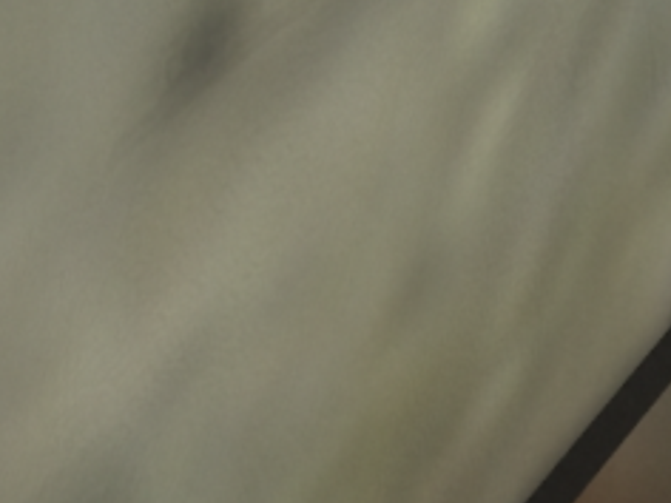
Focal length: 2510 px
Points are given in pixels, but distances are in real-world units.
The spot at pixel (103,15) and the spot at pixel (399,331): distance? 0.70 m
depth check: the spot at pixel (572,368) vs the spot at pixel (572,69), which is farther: the spot at pixel (572,368)
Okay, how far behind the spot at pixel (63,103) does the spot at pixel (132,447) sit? 0.28 m
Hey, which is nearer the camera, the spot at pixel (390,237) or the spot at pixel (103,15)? the spot at pixel (103,15)
